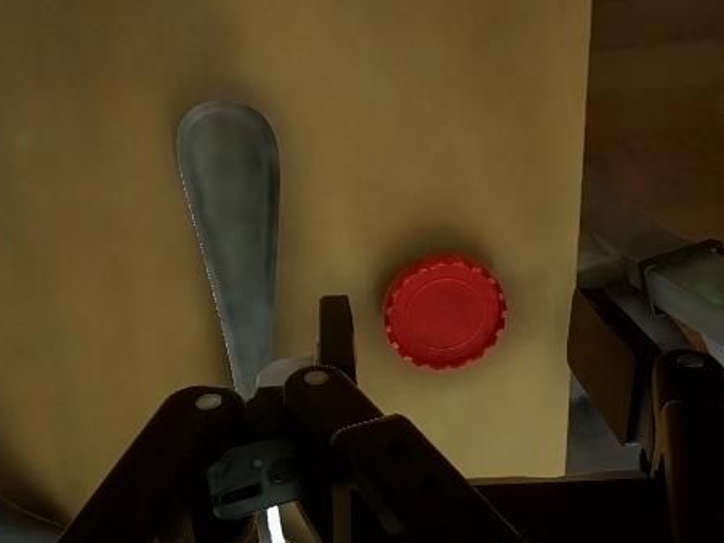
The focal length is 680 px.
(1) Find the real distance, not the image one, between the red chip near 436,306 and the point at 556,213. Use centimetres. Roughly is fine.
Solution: roughly 4 cm
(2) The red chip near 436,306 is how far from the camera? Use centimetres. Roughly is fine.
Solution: roughly 18 cm
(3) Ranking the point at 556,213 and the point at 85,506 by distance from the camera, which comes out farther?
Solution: the point at 556,213
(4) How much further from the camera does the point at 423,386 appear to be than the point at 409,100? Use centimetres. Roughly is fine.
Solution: roughly 3 cm
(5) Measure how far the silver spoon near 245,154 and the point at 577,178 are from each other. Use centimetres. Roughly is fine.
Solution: roughly 8 cm
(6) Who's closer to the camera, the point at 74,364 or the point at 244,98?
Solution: the point at 244,98
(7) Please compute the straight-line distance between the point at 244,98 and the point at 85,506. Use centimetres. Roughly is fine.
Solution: roughly 10 cm
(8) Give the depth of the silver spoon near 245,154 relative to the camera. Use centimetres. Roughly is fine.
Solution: roughly 16 cm
